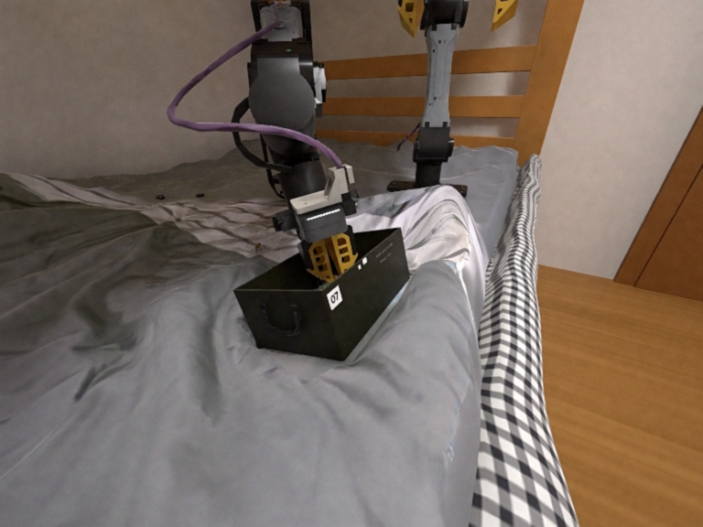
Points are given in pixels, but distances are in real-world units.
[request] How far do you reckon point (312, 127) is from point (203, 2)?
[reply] approximately 137.8 centimeters
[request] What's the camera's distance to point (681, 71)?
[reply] approximately 98.2 centimeters
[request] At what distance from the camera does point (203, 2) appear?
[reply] approximately 116.7 centimeters
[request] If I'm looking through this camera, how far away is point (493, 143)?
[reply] approximately 119.0 centimeters
